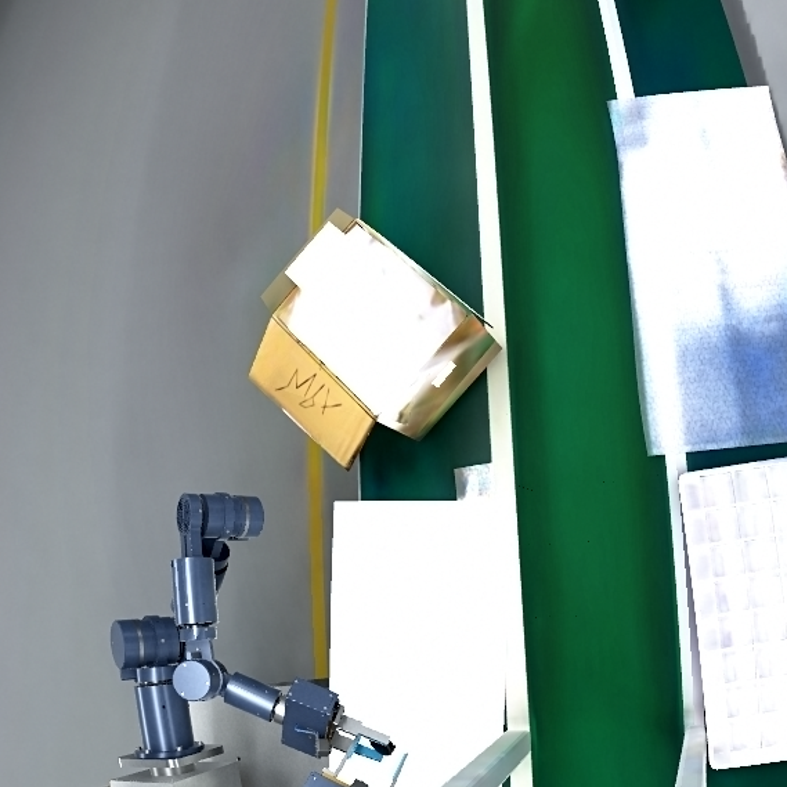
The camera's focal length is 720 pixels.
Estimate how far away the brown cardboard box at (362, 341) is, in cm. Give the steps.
Real span ~ 33.5 cm
Endpoints: (293, 420), (425, 271)
Span in the image = sqrt((425 - 293)**2 + (420 - 271)**2) = 199 px
Distance = focal length * real span / span in the image = 720 * 33.5 / 199 = 121.2 cm
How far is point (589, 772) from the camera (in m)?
1.126
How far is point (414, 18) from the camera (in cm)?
145.4
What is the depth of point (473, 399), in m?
1.274
